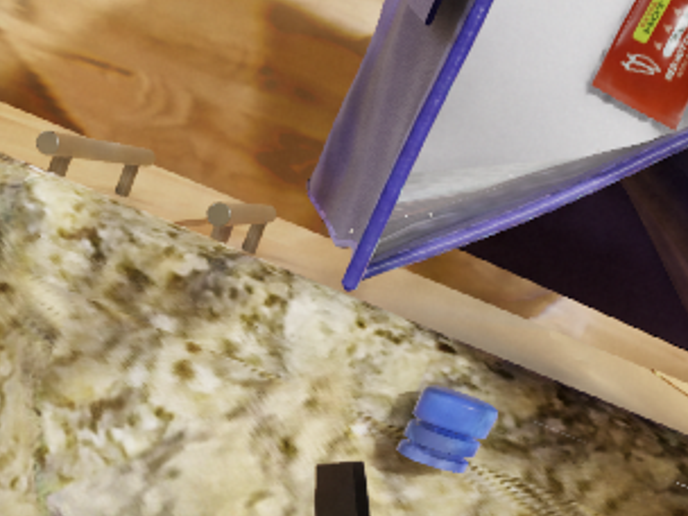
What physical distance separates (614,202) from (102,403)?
0.233 meters

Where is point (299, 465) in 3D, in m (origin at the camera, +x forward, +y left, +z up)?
(0.360, 0.014, -0.067)

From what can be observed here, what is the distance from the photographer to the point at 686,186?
1.221 ft

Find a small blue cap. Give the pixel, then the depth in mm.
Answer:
[462,424], 331 mm

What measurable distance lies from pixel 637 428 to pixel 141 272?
168 mm

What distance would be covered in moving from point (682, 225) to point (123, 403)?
20.8 centimetres

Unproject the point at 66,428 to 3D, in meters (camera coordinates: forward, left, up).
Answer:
(0.363, 0.092, -0.056)

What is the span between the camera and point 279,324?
0.358 m

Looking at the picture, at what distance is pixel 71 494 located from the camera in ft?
1.195

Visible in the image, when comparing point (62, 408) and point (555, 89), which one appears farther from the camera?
point (555, 89)

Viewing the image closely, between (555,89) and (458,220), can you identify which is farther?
(555,89)

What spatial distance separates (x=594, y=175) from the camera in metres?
0.212

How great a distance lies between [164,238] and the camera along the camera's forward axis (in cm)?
36.4

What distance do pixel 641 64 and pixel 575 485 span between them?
9.72 inches

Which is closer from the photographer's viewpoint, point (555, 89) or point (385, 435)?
point (385, 435)

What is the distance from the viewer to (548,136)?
542 millimetres

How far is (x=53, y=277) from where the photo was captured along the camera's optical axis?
14.19 inches

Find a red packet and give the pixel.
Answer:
[666, 41]

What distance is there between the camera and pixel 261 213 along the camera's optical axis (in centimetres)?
62.4
